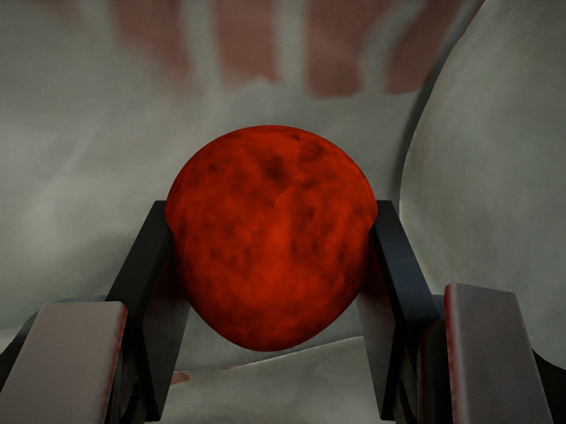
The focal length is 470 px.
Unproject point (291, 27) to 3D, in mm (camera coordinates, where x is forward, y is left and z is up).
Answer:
(156, -3, 61)

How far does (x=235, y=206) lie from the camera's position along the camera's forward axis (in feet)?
0.254

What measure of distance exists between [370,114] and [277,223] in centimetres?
11.5

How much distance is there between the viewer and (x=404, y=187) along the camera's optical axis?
174mm

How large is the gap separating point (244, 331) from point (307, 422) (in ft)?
0.236

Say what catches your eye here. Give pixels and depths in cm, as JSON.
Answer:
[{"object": "red ball", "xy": [277, 284], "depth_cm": 7.3}]

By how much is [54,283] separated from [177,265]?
91 millimetres

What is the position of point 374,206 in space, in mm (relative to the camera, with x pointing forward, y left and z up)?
(90, -18, 1)

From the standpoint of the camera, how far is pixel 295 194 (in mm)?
78

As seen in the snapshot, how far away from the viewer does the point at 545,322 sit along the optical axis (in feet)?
0.417

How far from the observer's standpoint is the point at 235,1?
0.146 m

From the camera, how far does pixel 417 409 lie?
6.2cm

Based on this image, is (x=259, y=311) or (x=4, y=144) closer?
(x=259, y=311)

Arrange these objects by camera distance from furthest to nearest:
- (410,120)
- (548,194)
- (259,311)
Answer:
(410,120)
(548,194)
(259,311)

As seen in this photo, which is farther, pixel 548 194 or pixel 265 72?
pixel 265 72

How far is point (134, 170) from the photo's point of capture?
0.152 meters

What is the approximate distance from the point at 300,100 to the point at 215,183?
96 millimetres

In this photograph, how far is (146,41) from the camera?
0.467 feet
